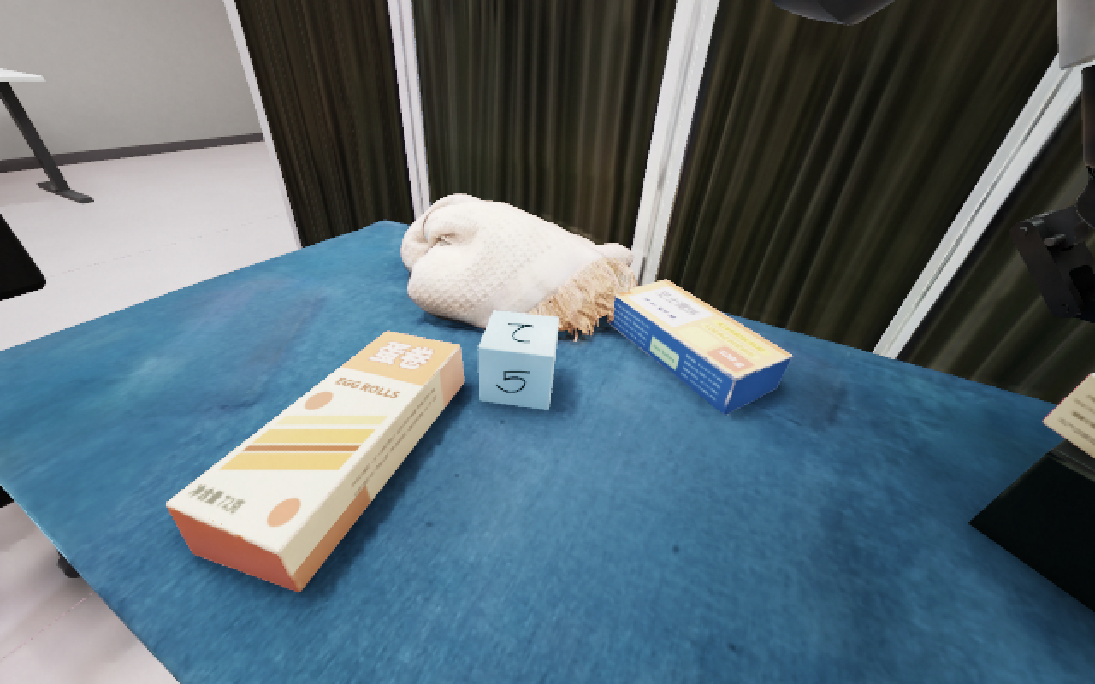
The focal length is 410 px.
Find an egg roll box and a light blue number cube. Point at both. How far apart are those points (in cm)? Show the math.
Egg roll box: pixel (365, 421), depth ≈ 32.0 cm
Light blue number cube: pixel (507, 347), depth ≈ 38.1 cm
Difference across the image ≈ 11.9 cm
Depth difference = 38.1 - 32.0 = 6.1 cm
Straight-line distance = √(difference across the image² + depth difference²) = √(11.9² + 6.1²) = 13.4 cm
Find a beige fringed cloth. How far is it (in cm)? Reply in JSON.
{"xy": [529, 271], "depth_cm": 49.9}
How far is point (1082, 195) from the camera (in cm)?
21.1
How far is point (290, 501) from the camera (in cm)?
26.0
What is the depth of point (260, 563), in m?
0.252
